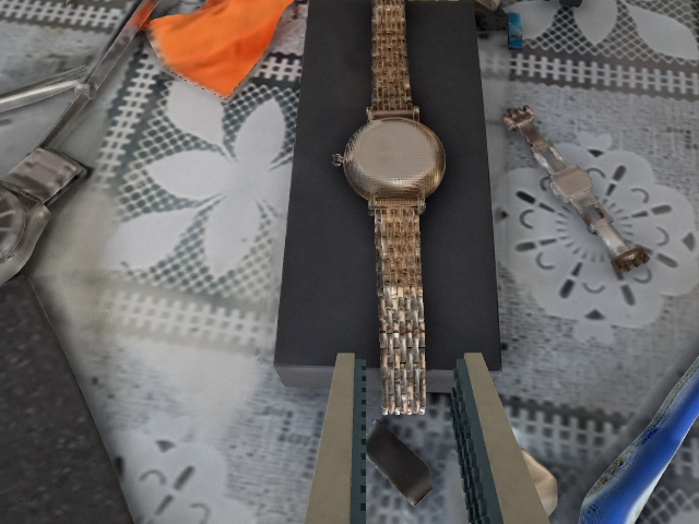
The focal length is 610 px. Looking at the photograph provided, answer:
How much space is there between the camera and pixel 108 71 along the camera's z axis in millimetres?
271

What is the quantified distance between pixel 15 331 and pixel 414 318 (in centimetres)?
14.0

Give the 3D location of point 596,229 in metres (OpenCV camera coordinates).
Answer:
(0.093, -0.012, 0.228)

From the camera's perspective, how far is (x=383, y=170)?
195 millimetres

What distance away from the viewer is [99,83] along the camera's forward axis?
0.268m

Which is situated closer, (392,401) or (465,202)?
(392,401)

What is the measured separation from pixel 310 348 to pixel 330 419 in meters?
0.045

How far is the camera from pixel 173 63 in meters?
0.274

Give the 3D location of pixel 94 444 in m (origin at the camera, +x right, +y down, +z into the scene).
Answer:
(-0.081, 0.058, 0.197)

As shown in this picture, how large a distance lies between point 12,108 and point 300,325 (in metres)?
0.177

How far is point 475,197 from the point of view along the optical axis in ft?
0.652

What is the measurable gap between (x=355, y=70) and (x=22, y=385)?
0.522 ft

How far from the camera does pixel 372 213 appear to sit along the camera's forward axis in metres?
0.192

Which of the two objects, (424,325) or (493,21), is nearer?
(424,325)

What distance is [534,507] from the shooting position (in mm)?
113

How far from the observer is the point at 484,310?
0.592 ft

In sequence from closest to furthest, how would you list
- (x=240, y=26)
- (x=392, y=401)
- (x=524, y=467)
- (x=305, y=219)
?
(x=524, y=467) → (x=392, y=401) → (x=305, y=219) → (x=240, y=26)
